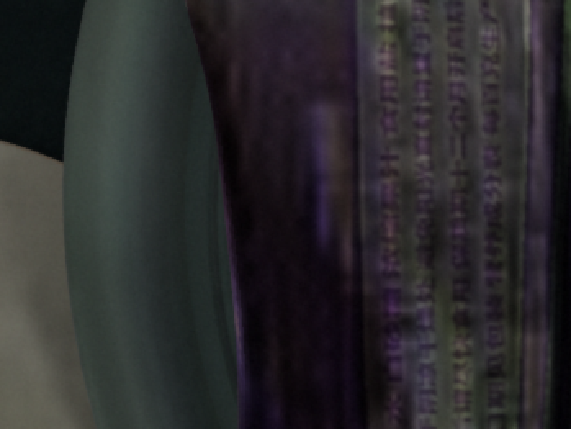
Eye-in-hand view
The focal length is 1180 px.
What's the range from the camera to the surface at (267, 254)?
(A) 14 cm
(B) 21 cm

(A)

What's the range from the camera to the surface at (362, 349)?
(A) 9 cm
(B) 20 cm
(C) 7 cm
(D) 14 cm

(D)

What's the range from the camera to the surface at (396, 174)?
(A) 14 cm
(B) 29 cm

(A)

